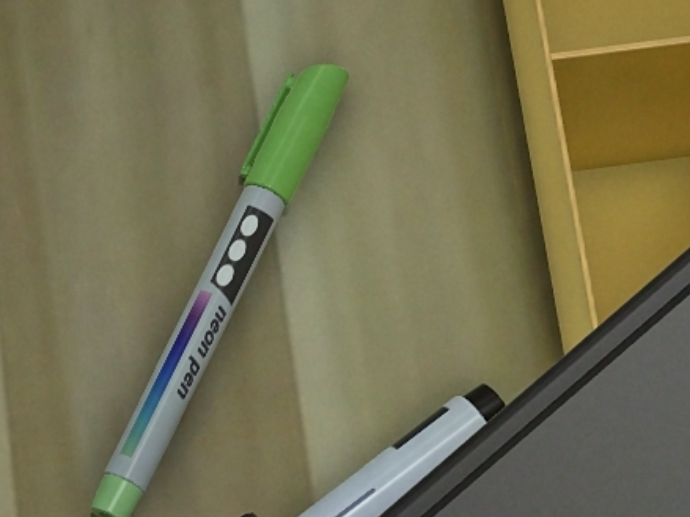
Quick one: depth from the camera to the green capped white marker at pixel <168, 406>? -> 105.3 cm.
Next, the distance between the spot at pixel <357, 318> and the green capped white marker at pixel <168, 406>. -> 5.9 cm.
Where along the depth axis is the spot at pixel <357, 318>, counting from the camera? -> 107.5 cm.
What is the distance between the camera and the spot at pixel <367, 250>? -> 108.2 cm.
